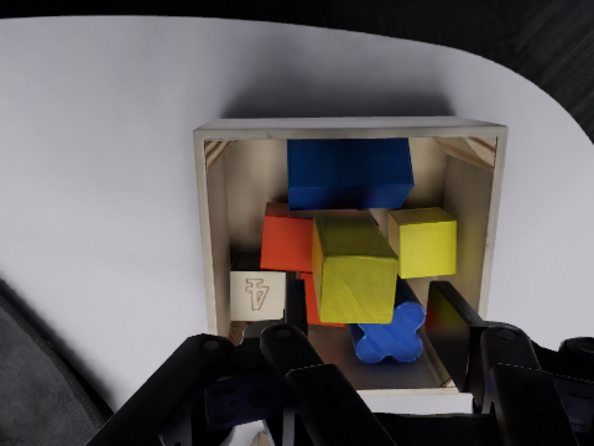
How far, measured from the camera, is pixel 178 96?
243 mm

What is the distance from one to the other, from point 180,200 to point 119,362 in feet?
0.38

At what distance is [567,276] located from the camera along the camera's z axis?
0.28m

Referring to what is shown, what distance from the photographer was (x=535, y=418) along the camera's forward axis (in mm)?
86

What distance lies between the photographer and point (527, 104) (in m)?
0.25

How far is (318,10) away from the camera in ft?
2.99

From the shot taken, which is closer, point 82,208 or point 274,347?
point 274,347

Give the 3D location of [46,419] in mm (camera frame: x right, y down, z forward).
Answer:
(-152, 119, 277)

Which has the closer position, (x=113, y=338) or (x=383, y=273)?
(x=383, y=273)

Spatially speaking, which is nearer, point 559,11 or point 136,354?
point 136,354

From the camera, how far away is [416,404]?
11.89 inches

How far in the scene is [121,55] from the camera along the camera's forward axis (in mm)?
236

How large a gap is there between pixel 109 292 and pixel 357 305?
16.6cm

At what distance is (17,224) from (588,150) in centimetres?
32.4

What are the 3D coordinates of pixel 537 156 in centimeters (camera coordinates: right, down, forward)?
(13.4, -3.7, 25.7)

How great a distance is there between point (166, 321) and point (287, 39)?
17.8 centimetres

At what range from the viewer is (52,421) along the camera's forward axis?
27.6 cm

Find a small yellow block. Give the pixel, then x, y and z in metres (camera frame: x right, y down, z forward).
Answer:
(431,255), at (0.069, 0.017, 0.237)
